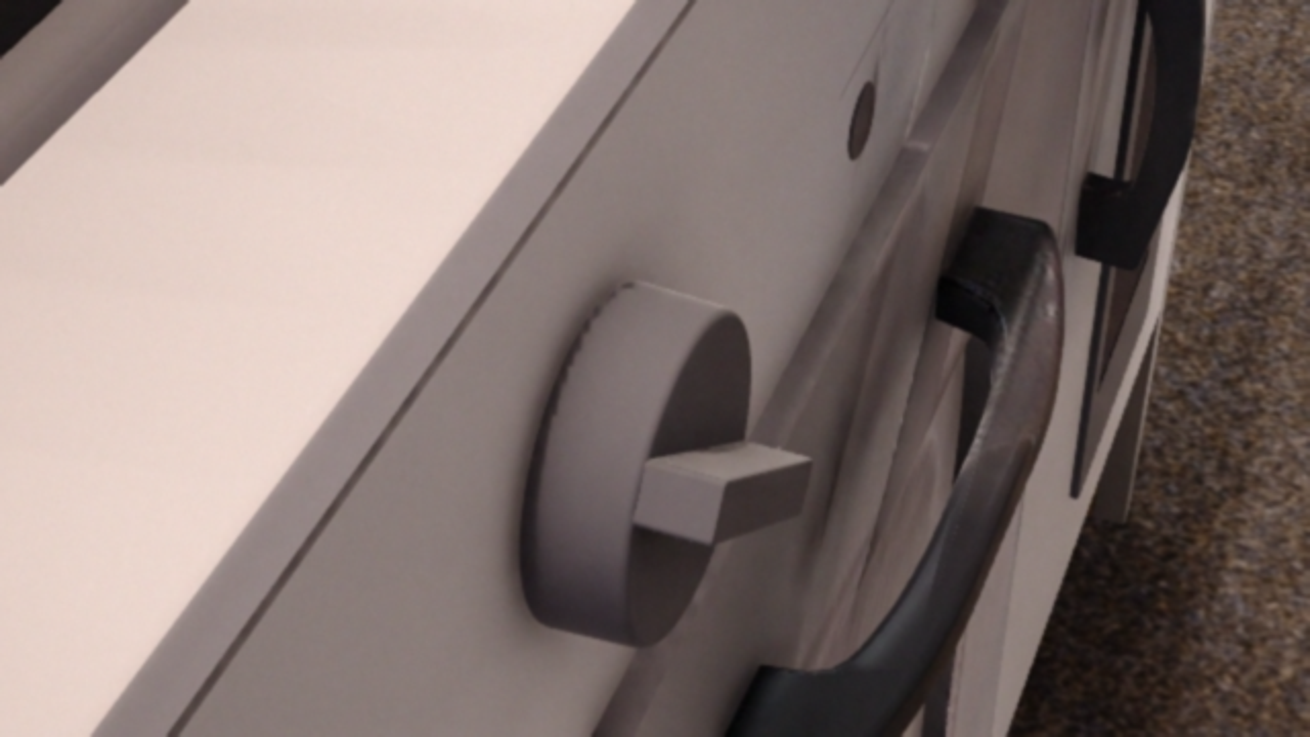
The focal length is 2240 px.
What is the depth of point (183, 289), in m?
0.195
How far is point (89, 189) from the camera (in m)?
0.206
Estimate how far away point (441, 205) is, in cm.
20.3
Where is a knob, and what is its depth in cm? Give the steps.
Position in the image: (674, 437)
Edge pixels: (626, 646), (712, 303)
Apparent size = sqrt((712 - 626)**2 + (646 - 303)**2) = 354 px
Physical size ~ 3.7 cm
Distance from the camera = focal length * physical size / apparent size = 2240 * 3.7 / 354 = 23.4 cm
